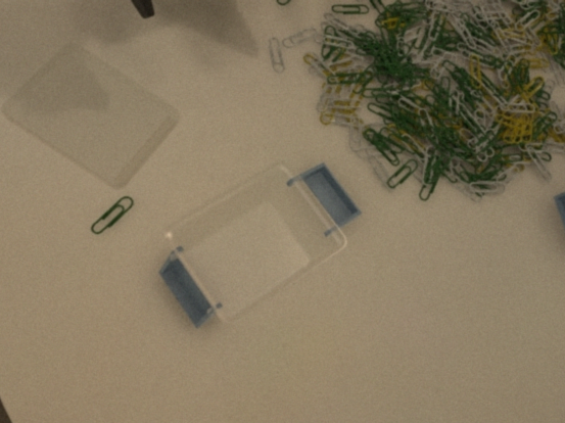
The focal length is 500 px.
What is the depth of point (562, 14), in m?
0.40
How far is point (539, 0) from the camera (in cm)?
40.0
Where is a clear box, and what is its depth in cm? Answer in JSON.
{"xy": [269, 253], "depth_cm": 29.6}
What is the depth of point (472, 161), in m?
0.34
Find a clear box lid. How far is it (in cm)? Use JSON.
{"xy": [67, 100], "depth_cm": 29.9}
